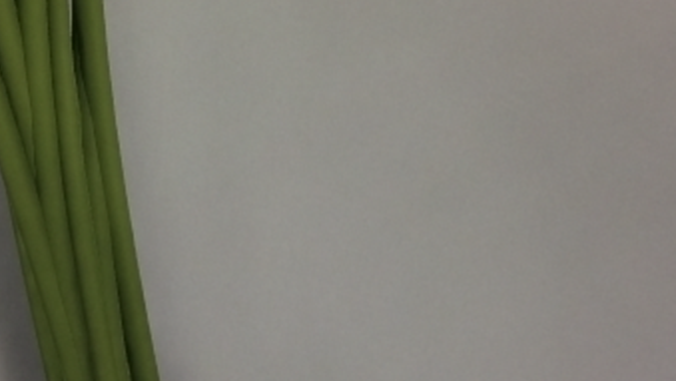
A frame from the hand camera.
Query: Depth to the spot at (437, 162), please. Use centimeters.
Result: 30.2 cm
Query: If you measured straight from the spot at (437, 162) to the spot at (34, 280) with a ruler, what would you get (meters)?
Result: 0.089 m
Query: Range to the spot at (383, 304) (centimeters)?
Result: 29.9 cm
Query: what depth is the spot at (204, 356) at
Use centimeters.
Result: 28.5 cm
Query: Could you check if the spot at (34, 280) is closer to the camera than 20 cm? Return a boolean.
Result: false
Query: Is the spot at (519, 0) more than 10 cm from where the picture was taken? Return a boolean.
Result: true
